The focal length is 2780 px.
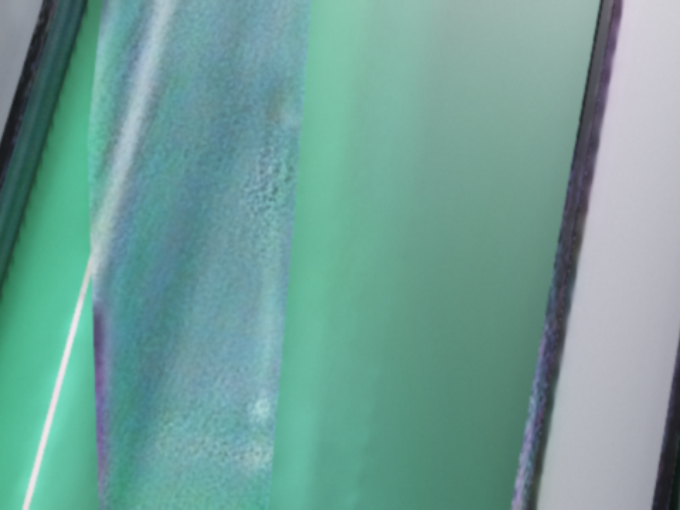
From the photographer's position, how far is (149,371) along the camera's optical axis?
3.630ft

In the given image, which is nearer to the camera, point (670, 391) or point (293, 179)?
point (670, 391)

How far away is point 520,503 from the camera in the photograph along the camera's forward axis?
103.2cm

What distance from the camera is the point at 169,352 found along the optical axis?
3.635ft

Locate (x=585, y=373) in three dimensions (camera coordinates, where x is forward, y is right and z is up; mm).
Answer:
(1090, 97, -46)

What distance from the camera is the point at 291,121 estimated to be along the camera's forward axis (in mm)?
1133

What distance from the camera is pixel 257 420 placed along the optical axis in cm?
109.7

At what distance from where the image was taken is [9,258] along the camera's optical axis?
1.119 meters

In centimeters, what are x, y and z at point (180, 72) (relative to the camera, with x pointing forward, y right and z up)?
(114.3, -6.6, 7.5)

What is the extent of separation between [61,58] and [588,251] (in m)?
0.228

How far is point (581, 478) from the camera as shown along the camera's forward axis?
3.537ft

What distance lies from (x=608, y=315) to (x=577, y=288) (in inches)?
0.65

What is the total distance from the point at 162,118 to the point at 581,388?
0.674ft

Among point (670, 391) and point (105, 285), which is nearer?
point (670, 391)

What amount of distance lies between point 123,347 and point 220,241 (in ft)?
0.190

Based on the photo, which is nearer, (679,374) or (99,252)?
(679,374)

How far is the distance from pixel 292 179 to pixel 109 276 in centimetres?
8.4

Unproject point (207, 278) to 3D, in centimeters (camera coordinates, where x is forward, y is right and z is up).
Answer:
(111.6, -5.3, -0.9)

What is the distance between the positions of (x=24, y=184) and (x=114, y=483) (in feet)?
0.414

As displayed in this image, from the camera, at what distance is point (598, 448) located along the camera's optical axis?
3.546ft

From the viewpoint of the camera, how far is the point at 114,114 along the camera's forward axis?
44.87 inches
